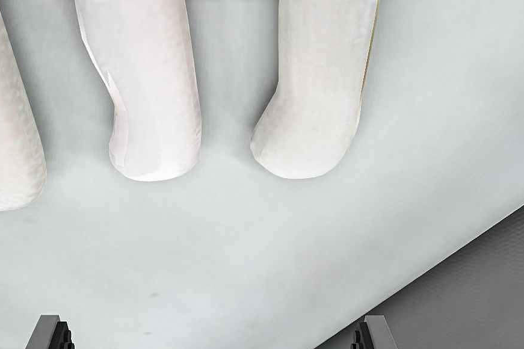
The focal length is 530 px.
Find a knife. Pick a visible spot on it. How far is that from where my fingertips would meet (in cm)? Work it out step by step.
Where the fingertips would meet: pixel (213, 326), depth ≈ 14.4 cm
Knife: pixel (316, 135), depth ≈ 18.6 cm
Forward = object depth - fingertip depth = 18.6 - 14.4 = 4.2 cm
Right of the fingertips ≈ 3.5 cm
Down from the fingertips ≈ -6.0 cm
Total distance = sqrt(forward^2 + right^2 + down^2) = sqrt(4.2^2 + 3.5^2 + (-6.0)^2) = 8.1 cm
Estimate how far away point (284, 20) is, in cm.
15.8
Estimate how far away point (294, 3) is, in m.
0.15
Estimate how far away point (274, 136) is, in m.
0.19
